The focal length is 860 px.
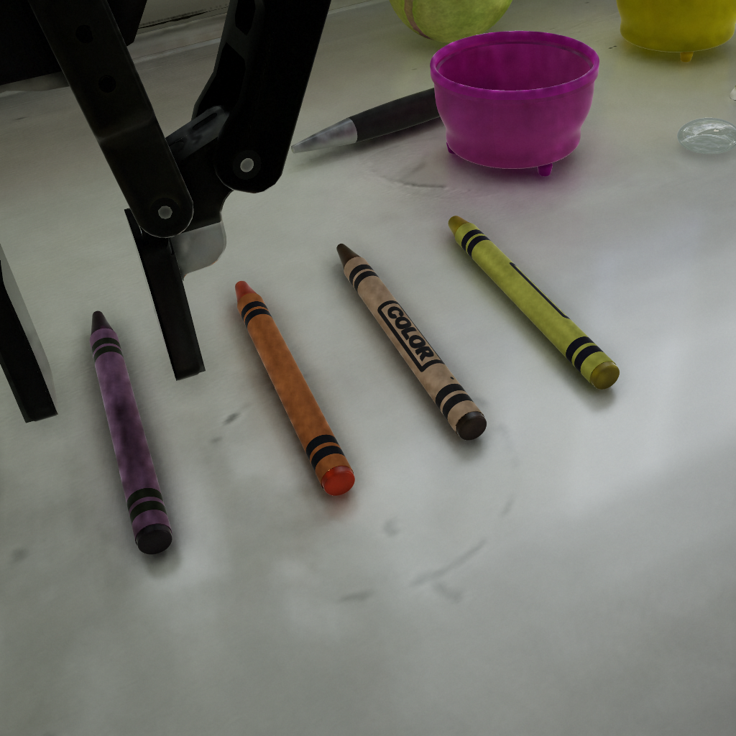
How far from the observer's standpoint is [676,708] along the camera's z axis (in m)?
0.150

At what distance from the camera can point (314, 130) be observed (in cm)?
34.9

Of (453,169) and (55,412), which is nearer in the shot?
(55,412)

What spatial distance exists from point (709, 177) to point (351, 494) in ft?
0.600

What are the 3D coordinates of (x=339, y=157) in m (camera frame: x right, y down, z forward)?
(-0.011, -0.081, 0.328)

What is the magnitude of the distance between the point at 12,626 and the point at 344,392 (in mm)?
94

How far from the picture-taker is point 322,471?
0.191 m

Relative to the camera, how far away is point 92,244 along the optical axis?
0.955 ft

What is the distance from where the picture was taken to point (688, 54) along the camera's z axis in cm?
36.9

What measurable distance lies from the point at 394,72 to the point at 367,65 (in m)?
0.017

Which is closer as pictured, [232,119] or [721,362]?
[232,119]

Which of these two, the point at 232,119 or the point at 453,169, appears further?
the point at 453,169

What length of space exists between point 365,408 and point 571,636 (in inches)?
3.08

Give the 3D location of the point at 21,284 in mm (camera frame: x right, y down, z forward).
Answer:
(-111, -27, 275)

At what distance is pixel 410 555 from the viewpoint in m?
0.180

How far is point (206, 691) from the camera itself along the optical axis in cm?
15.9

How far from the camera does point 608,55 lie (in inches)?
15.23
